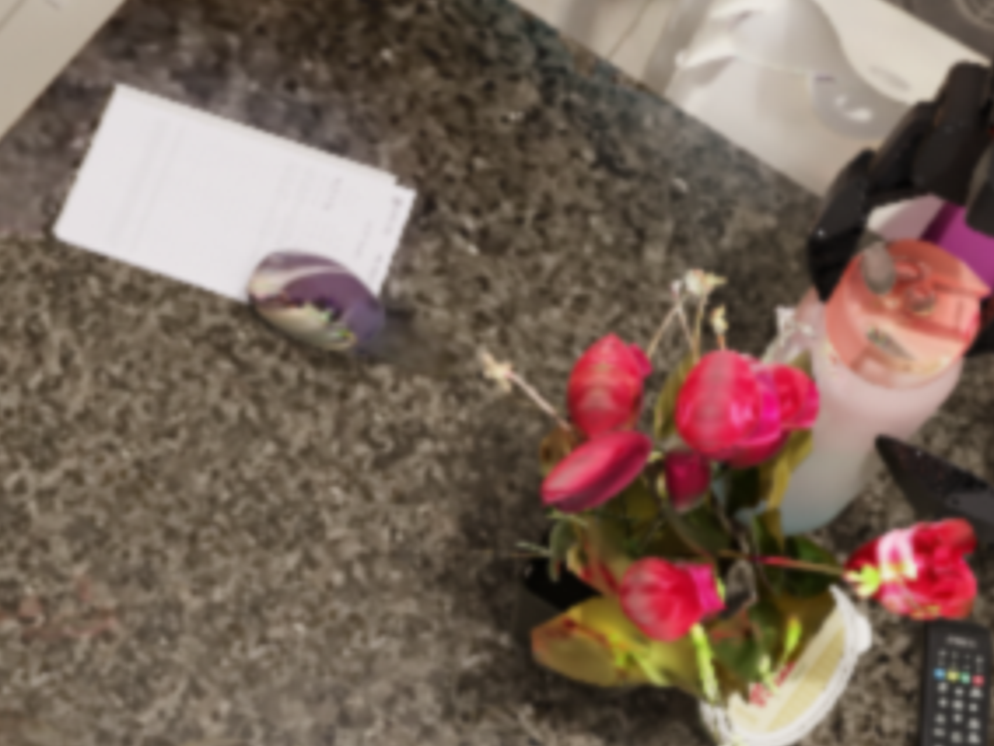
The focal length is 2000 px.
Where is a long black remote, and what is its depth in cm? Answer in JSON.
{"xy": [939, 709], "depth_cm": 130.3}
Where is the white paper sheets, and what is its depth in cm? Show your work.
Position in the image: (229, 180)
Opposite edges: (88, 167), (387, 265)
Size in pixels = sqrt((387 - 88)^2 + (265 - 167)^2) = 315 px
Actual size: about 21.8 cm
Depth = focal length * actual size / size in pixels = 2000 * 21.8 / 315 = 138.4 cm
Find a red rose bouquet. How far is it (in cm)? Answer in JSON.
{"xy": [659, 579], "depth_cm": 102.8}
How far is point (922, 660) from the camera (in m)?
1.32
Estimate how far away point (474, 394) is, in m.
1.36
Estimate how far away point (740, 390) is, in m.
0.95
